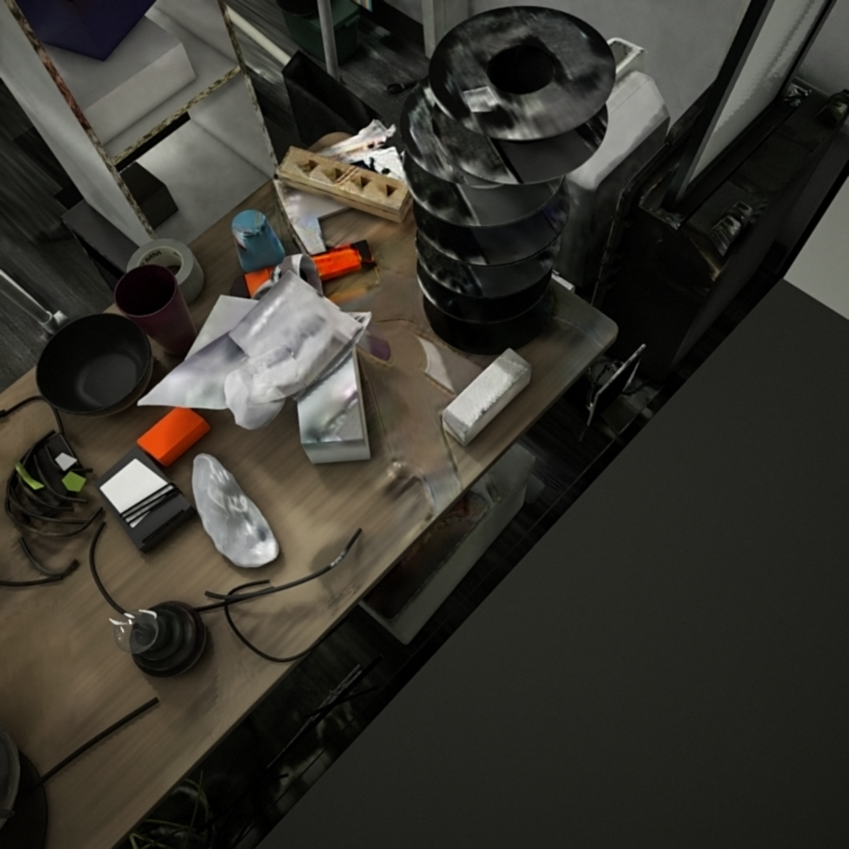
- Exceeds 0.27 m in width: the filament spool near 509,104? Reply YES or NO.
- NO
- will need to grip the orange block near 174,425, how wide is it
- 0.056 m
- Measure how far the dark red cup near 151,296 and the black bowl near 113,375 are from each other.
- roughly 0.141 m
